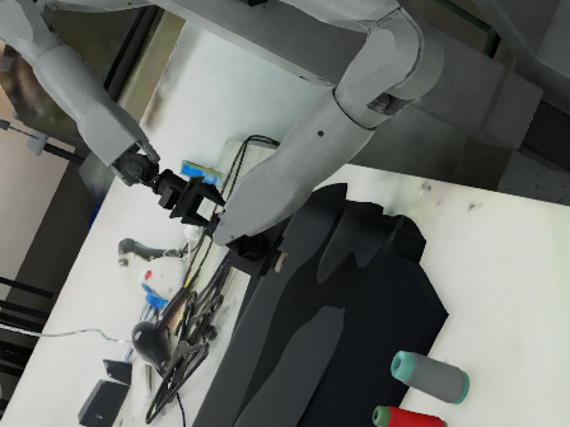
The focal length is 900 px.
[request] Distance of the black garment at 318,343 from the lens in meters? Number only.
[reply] 1.63
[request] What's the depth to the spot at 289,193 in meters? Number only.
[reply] 1.46
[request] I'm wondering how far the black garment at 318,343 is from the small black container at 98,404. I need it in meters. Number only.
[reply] 1.29
